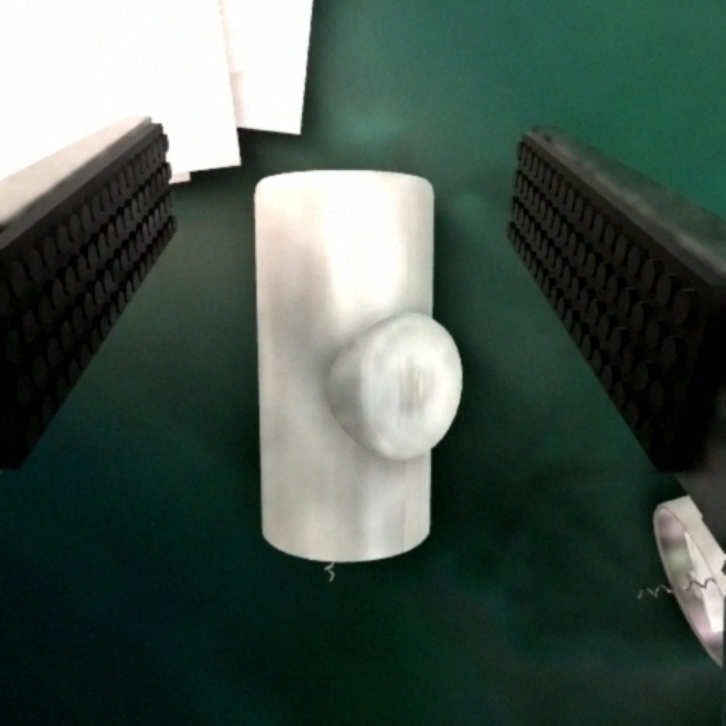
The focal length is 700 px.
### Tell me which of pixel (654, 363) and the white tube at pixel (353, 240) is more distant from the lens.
white tube at pixel (353, 240)

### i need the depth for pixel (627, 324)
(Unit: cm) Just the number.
7.8

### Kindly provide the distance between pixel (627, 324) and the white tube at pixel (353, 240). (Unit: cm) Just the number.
8.7

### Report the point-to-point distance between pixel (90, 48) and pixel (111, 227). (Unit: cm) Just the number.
10.3

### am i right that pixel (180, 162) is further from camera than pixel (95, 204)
Yes.

